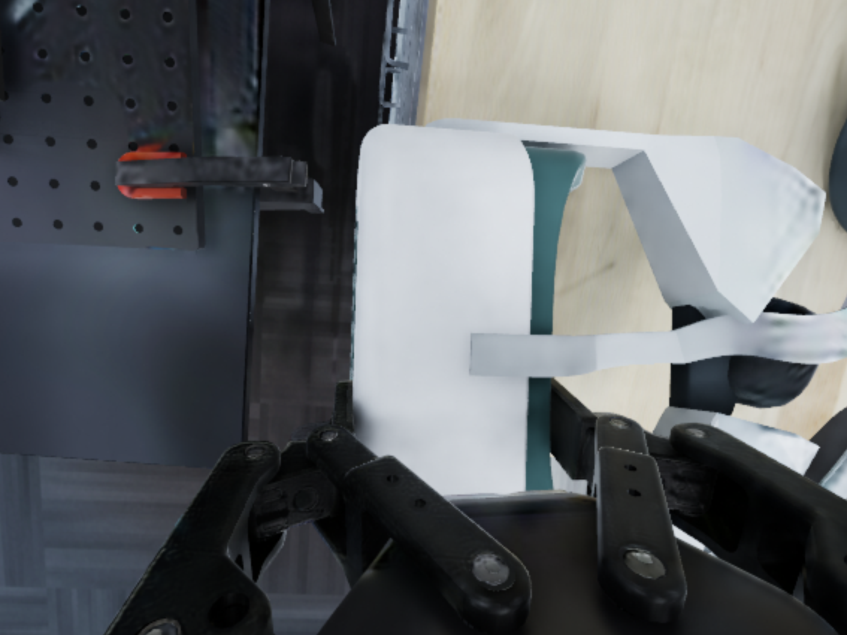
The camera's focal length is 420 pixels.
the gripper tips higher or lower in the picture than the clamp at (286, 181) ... Lower.
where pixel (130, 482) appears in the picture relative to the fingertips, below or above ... Below.
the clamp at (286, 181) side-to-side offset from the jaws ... Left 71 millimetres.
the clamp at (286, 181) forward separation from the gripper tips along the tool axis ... 107 millimetres.
